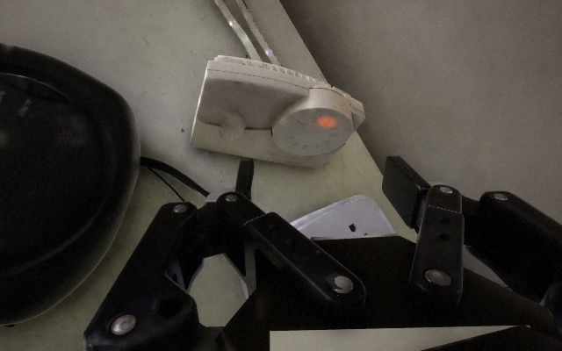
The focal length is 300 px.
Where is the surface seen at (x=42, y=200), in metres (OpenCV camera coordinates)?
(-0.107, 0.011, 0.136)

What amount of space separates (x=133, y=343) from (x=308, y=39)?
356 millimetres

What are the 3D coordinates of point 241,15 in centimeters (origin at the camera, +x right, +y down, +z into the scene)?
(-3.5, -14.5, 27.4)

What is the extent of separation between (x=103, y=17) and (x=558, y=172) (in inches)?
13.49

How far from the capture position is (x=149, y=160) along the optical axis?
0.610 feet

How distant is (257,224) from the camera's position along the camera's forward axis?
9.5cm

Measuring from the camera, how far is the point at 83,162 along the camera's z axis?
0.147 metres

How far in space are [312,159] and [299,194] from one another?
0.099 ft

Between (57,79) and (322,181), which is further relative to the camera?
(322,181)

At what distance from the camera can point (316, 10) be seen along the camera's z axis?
0.328 m

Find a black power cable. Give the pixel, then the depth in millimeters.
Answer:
(156, 166), 188 millimeters

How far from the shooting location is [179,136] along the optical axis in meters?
0.220

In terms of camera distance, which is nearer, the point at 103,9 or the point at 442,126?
the point at 103,9

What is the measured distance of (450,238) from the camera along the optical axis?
0.089 metres

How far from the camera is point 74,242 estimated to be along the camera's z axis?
14.0 cm

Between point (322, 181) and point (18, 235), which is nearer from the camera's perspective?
point (18, 235)

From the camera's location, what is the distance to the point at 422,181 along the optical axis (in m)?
0.134

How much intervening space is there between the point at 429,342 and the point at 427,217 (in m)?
0.043
